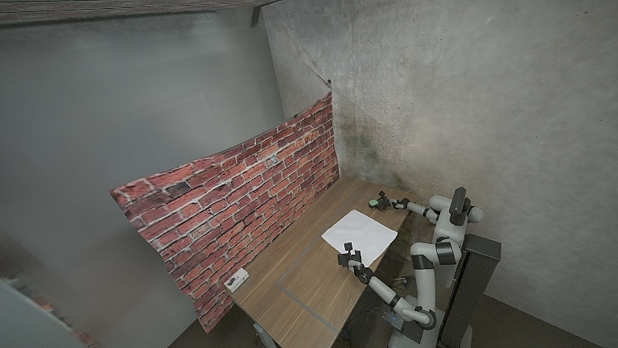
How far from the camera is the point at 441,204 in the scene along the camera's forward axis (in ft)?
4.00

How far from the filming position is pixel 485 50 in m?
1.23

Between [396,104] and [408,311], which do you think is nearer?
[408,311]

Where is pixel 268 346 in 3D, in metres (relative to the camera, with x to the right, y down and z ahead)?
(-0.243, 1.032, 1.350)

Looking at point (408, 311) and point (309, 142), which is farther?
point (309, 142)

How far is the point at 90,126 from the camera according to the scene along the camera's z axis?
130.8cm

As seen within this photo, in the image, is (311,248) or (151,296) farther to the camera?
(151,296)

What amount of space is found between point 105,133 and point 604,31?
2.55 m

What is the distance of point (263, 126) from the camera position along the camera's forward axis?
7.570 ft

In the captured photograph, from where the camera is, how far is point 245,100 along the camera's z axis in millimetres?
2068

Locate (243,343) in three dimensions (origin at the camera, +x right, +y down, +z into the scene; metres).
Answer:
(-0.568, 1.468, 1.955)

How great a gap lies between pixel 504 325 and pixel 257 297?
6.401 ft

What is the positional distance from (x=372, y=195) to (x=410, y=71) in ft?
3.34

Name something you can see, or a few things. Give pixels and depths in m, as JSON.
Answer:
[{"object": "white box", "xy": [233, 283], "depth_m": 1.422}]

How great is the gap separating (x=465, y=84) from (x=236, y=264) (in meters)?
1.83

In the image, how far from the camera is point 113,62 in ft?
4.34

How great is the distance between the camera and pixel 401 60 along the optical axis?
150.4 centimetres

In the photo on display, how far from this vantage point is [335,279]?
1397 mm
